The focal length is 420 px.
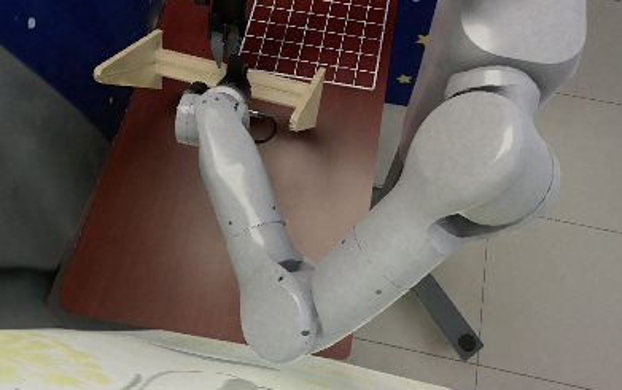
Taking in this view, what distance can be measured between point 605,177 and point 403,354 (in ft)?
3.683

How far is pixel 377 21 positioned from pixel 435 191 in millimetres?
828

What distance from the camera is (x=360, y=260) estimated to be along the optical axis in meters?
0.435

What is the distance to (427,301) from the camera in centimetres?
143.7

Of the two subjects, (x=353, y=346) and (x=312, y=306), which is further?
(x=353, y=346)

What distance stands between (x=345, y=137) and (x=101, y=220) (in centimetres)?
57.4

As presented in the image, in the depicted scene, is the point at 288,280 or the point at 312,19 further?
the point at 312,19

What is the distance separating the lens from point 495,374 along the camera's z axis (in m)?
1.489

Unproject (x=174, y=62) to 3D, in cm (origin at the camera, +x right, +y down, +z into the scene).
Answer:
(-28.5, -27.6, 87.1)

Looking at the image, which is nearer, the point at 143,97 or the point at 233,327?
the point at 233,327

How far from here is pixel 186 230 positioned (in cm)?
92.1

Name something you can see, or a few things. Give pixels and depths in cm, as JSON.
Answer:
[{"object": "light wooden stand", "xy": [148, 62], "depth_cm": 86.5}]

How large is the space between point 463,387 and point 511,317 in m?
0.311

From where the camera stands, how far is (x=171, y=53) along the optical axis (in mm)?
864

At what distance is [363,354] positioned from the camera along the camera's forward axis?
152.6cm

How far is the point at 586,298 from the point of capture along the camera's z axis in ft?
5.092

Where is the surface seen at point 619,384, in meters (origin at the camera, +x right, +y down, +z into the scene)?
(1.099, 0.673, 1.463)

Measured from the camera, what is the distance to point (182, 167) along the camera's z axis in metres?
0.964
